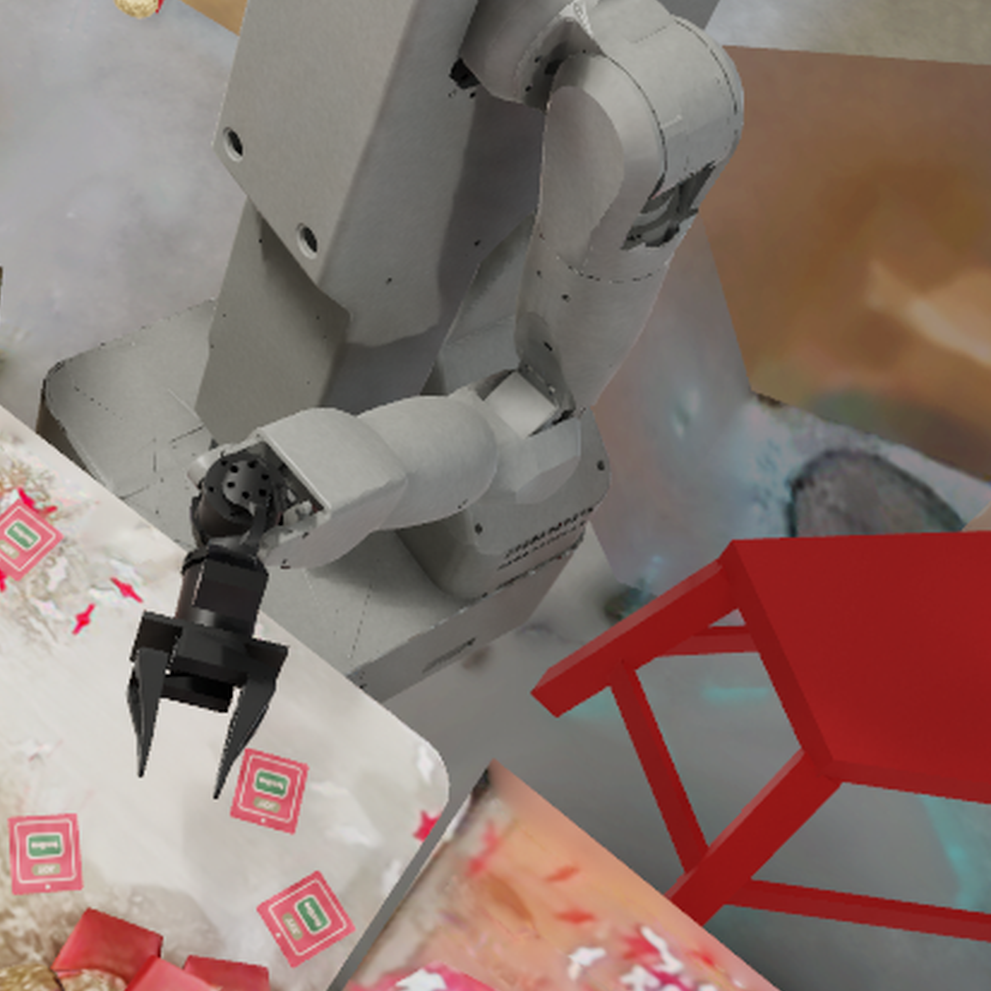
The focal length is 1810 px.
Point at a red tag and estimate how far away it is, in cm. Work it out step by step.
Position in the image: (34, 850)
Edge pixels: (42, 816), (47, 892)
Apparent size = sqrt((47 - 42)^2 + (892 - 816)^2) = 76 px
Physical size ≈ 5.4 cm
Depth = focal length * physical size / apparent size = 1810 * 5.4 / 76 = 128.6 cm
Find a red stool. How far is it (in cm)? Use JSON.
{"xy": [905, 656], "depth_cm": 187.1}
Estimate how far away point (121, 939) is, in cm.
123.2
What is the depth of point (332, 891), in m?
1.31
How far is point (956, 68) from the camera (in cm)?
222.5
